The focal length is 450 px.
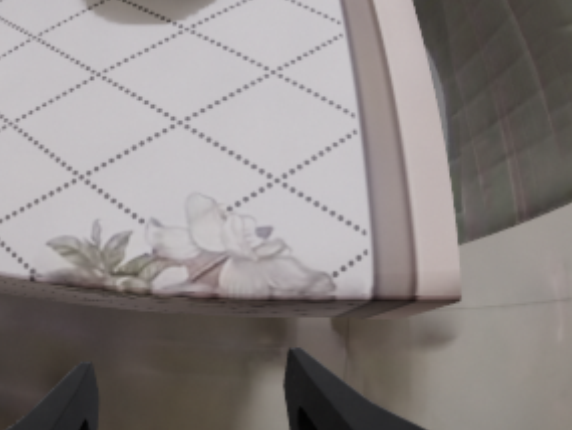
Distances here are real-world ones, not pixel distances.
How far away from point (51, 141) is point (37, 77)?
5.1cm

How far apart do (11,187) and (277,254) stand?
0.154m

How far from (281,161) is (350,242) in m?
0.056

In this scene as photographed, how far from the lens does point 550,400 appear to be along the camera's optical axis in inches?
37.19

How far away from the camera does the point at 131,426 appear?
0.847 m

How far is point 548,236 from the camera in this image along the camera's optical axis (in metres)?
1.062

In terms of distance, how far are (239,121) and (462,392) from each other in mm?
940

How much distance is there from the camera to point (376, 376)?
932mm

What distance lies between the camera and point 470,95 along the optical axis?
541mm

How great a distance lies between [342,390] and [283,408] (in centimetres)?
89.3

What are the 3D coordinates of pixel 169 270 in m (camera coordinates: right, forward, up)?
(-0.057, 0.218, -0.028)

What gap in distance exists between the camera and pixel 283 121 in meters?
0.248

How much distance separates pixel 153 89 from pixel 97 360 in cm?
80.9

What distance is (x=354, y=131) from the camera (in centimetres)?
25.1

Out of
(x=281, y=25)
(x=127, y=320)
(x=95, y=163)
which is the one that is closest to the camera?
(x=95, y=163)

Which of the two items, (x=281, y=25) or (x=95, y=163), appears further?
(x=281, y=25)

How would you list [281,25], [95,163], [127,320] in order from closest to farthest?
1. [95,163]
2. [281,25]
3. [127,320]

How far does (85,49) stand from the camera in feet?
0.824

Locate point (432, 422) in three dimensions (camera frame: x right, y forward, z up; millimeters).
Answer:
(345, 913, -464)

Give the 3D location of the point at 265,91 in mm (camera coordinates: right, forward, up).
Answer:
(-11, 253, 71)

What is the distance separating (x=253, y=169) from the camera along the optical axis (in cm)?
23.8

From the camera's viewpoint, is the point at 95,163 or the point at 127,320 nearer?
the point at 95,163
